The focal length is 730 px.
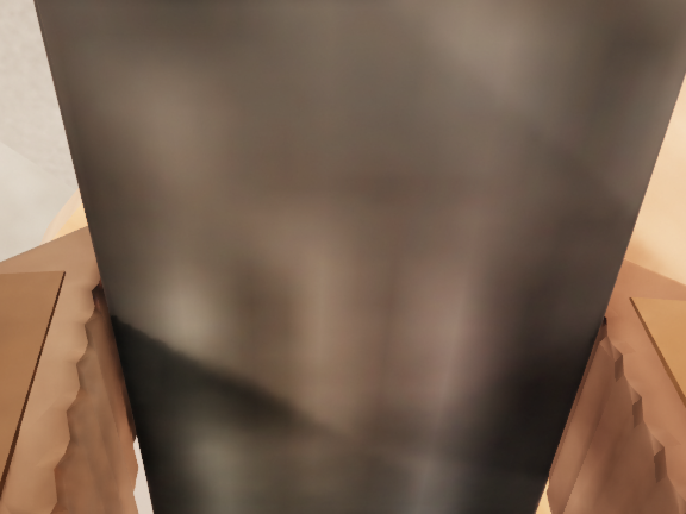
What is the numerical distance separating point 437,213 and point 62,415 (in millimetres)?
36

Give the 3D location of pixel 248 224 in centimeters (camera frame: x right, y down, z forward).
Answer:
(-0.8, -0.3, 6.5)

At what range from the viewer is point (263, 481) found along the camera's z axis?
8.9 centimetres

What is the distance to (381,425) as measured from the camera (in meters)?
0.08

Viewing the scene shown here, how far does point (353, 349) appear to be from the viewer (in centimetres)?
7.5

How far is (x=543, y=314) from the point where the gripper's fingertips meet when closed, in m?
0.03

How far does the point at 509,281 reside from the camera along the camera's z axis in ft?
0.23

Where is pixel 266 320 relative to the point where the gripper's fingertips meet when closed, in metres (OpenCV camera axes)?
(-0.007, 0.003, -0.024)

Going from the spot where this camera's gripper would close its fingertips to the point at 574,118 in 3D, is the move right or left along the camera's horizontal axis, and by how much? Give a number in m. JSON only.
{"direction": "right", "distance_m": 0.019}

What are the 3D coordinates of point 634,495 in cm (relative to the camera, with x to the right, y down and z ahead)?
(2.4, 2.0, 6.2)

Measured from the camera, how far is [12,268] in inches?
2.98

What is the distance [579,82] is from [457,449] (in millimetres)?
47

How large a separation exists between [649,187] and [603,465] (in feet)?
0.22

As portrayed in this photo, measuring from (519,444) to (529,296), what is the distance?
0.02 metres

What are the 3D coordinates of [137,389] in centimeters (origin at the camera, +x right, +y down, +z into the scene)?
(-2.2, 1.4, 7.8)

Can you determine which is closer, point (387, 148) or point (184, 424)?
point (387, 148)

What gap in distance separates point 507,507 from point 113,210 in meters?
0.06

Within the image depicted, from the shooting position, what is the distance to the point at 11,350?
0.06m

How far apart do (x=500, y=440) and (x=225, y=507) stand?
0.04m

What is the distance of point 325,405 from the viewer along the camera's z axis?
0.08 m

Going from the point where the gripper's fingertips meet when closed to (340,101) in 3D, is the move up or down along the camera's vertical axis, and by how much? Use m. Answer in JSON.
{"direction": "up", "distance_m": 0.016}

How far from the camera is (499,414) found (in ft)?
0.27

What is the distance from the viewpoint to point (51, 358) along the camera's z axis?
61mm
